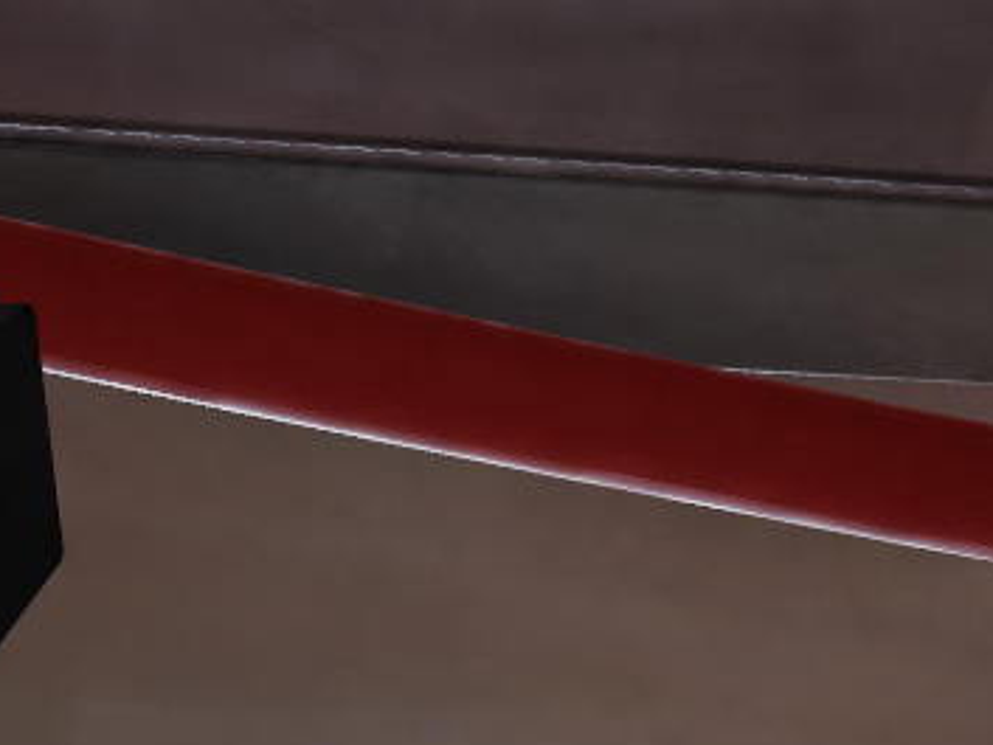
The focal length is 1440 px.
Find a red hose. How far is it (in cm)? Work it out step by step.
Pixel: (836, 462)
Opposite edges: (350, 435), (379, 298)
Size in the image = sqrt((379 - 350)^2 + (435 - 298)^2) = 140 px
True size: about 2.0 cm
Depth = focal length * true size / size in the image = 1440 * 2.0 / 140 = 20.6 cm
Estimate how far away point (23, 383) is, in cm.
9.6
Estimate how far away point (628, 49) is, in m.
0.220
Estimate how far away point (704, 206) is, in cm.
23.4
